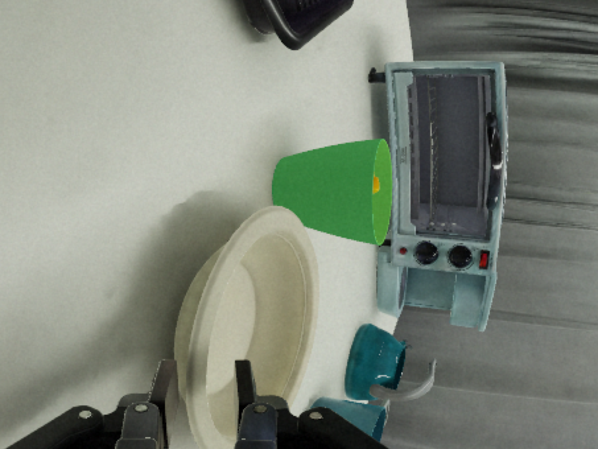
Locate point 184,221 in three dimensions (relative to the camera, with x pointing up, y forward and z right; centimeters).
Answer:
(0.2, 21.1, -6.2)

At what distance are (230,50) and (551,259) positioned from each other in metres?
1.590

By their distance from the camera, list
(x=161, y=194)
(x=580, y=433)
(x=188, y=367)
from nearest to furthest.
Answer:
(x=188, y=367) < (x=161, y=194) < (x=580, y=433)

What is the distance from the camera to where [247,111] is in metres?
0.265

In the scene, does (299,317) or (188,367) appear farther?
(299,317)

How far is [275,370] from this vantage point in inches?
11.25

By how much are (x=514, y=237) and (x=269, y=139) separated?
4.921 ft

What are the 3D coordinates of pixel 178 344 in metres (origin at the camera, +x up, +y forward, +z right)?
(-0.059, 0.188, -0.058)

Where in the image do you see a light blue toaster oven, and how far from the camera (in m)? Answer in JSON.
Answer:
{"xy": [456, 165], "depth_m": 0.563}

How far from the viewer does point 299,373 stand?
0.932ft

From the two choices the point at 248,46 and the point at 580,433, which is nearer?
the point at 248,46

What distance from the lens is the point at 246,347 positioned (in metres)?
0.281

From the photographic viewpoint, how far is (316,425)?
116 millimetres

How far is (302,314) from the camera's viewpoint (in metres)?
0.295

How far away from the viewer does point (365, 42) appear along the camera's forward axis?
567 mm

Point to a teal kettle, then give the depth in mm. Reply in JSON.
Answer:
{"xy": [374, 358], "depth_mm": 561}

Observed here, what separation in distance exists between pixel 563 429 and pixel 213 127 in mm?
1126

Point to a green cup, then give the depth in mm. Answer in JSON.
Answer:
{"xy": [325, 180], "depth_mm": 276}

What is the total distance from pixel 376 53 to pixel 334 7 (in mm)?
328

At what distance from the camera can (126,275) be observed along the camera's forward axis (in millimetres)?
173
